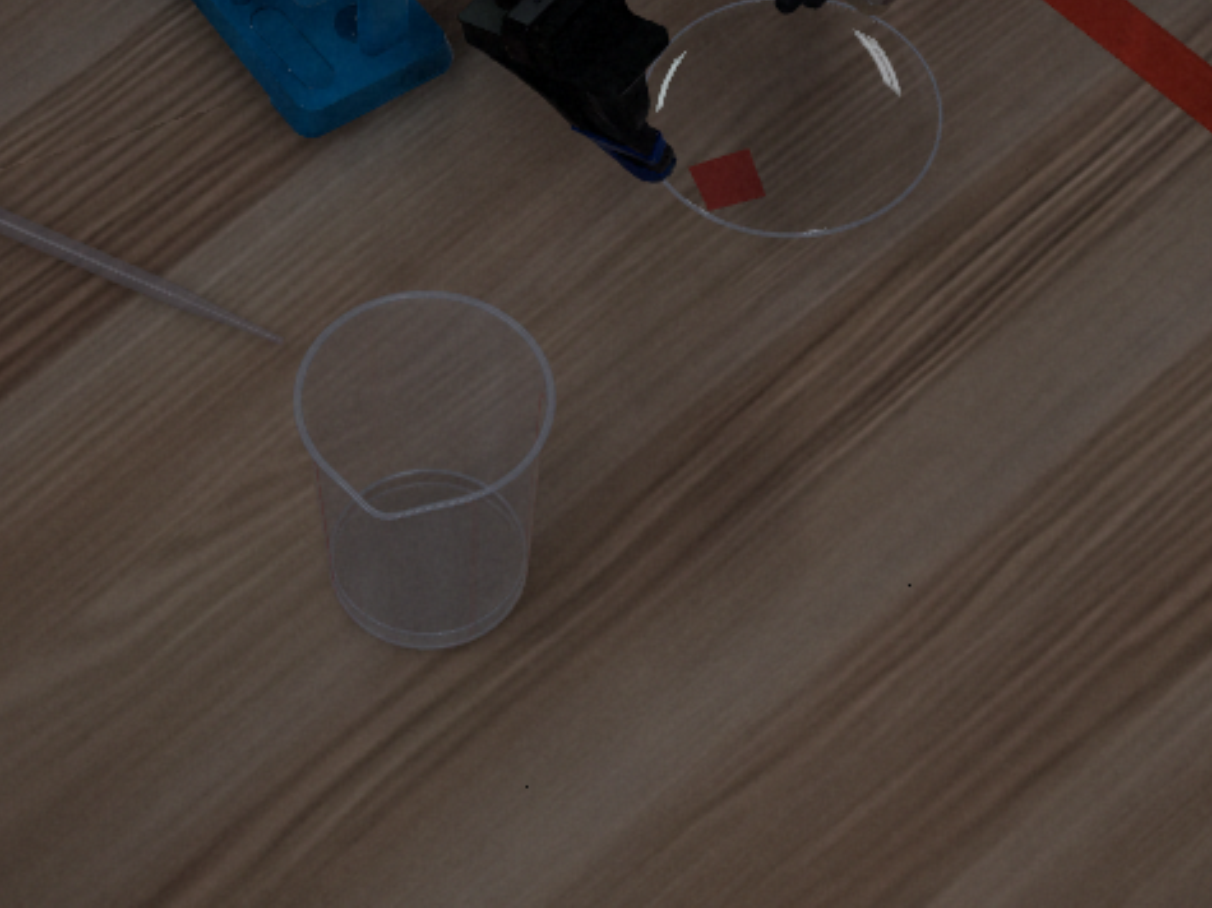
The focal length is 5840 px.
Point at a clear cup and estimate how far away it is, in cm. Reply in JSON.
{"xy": [442, 503], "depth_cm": 169.8}
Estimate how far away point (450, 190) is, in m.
1.879
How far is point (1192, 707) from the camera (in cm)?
177.1
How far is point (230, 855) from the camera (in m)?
1.738
